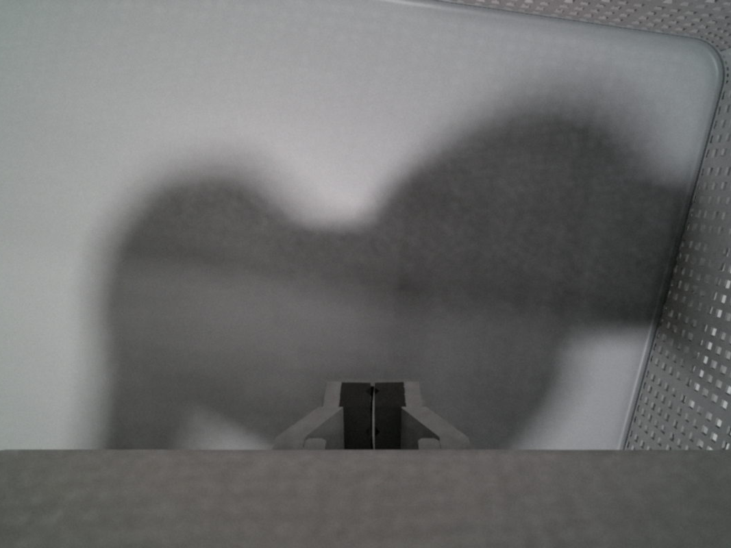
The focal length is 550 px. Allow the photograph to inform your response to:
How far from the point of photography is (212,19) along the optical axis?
0.22m

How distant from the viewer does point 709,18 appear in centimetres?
19.7

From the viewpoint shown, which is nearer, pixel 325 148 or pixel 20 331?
pixel 325 148

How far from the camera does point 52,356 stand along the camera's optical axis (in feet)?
0.85

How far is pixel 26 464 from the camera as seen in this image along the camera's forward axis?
12.7cm

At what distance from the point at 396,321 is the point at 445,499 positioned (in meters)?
0.14

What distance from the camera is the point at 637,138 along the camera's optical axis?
0.751 ft

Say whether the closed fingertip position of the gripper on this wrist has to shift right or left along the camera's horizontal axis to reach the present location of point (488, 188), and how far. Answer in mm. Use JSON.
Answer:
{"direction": "right", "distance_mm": 50}

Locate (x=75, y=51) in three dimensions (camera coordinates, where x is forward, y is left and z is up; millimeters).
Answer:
(226, 117, 90)

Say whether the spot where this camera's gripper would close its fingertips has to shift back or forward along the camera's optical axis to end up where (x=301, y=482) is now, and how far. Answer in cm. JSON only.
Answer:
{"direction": "back", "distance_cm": 6.5}

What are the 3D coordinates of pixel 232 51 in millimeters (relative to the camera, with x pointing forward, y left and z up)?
(225, 54, 90)

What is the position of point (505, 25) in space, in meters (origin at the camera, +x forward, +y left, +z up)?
(0.220, -0.056, 0.099)

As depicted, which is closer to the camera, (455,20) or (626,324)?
(455,20)

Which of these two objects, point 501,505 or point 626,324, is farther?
point 626,324

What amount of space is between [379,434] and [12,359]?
191mm

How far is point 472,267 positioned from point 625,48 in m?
0.11

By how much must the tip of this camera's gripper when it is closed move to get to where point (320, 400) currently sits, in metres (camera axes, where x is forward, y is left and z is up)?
(0.075, 0.023, -0.018)

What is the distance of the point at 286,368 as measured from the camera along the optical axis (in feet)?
0.84

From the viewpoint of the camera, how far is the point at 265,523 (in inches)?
4.33

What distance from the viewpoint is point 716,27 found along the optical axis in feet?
0.67

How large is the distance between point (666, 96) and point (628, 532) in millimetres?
186

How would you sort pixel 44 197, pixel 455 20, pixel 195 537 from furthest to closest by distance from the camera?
1. pixel 44 197
2. pixel 455 20
3. pixel 195 537

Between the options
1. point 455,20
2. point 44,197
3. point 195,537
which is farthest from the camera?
point 44,197

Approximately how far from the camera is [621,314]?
24.7 cm

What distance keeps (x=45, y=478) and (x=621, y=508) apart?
0.404 feet

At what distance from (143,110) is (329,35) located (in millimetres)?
83

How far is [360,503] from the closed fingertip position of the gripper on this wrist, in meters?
0.07
